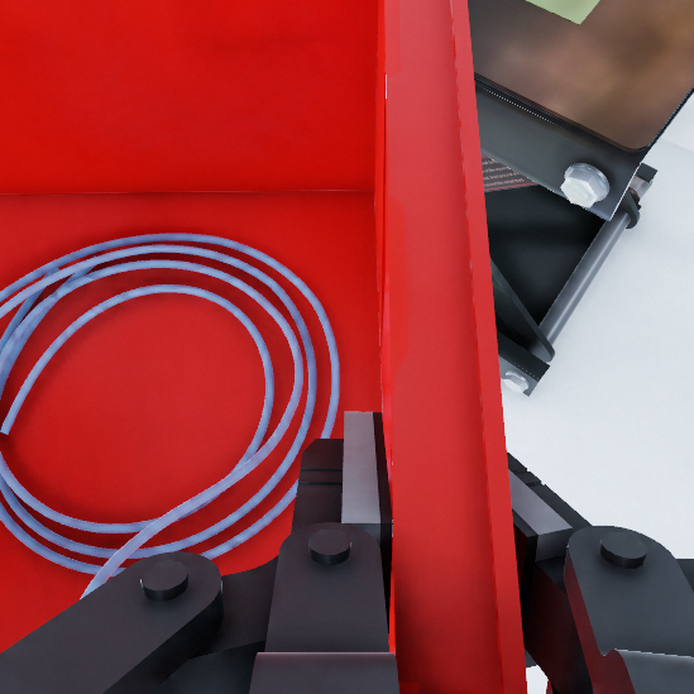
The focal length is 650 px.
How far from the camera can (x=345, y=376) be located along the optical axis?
0.231 metres

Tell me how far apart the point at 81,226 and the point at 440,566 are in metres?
0.234

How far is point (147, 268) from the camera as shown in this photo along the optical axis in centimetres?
25.6

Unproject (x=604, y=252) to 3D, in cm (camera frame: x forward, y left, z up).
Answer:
(56.4, -22.2, 8.1)

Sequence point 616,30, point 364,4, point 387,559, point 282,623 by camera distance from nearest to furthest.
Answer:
point 282,623 < point 387,559 < point 364,4 < point 616,30

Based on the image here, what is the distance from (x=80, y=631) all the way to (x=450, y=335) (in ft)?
0.191

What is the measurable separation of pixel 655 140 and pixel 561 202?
1.127ft

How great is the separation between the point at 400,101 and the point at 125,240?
174 mm

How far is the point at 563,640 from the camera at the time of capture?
78 mm

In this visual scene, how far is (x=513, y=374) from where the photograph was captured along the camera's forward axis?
1.739ft

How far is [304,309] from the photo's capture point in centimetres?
24.2

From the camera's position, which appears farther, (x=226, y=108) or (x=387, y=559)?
(x=226, y=108)

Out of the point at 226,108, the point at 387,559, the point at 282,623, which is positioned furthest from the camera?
the point at 226,108

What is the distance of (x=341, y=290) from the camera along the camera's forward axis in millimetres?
243

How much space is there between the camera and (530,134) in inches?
11.93

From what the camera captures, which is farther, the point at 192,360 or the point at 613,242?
the point at 613,242

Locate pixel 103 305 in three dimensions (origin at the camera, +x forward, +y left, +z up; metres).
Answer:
(0.246, 0.093, 0.016)

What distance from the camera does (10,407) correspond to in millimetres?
240

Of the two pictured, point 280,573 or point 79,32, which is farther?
point 79,32

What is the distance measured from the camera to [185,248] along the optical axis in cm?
24.9

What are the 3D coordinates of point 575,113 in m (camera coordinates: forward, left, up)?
(0.284, -0.099, 0.101)

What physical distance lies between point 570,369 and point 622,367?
43 mm

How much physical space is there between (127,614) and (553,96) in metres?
0.285
